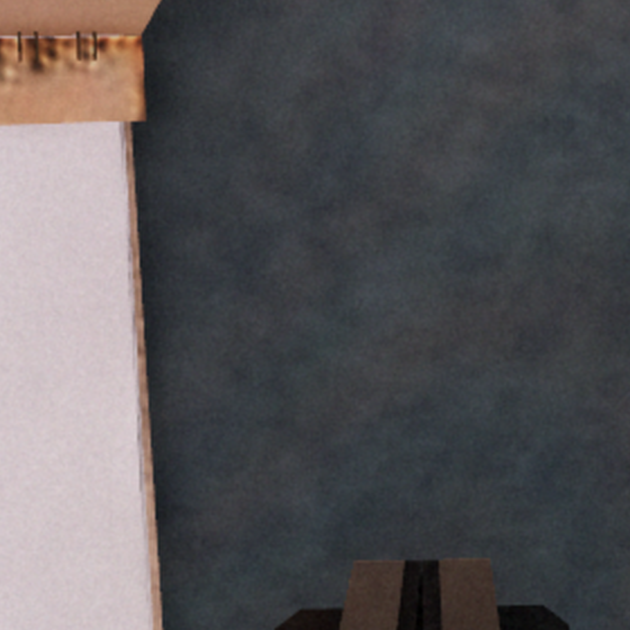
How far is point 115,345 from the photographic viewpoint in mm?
268

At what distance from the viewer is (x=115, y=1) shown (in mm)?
237

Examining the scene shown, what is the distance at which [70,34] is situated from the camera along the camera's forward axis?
256 millimetres

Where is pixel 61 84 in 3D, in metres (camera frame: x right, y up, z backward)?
(-0.041, 0.037, -0.257)

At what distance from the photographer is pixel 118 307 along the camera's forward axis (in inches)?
10.52

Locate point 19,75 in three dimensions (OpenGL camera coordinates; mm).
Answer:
(-47, 38, -255)

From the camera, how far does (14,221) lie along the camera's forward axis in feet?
0.855

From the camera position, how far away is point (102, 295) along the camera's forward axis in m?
0.266

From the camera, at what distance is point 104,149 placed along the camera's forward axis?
0.859 ft

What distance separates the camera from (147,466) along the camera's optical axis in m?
0.285

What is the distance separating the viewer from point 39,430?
268 mm

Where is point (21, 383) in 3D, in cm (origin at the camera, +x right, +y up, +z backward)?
(-4.9, -1.1, -26.6)
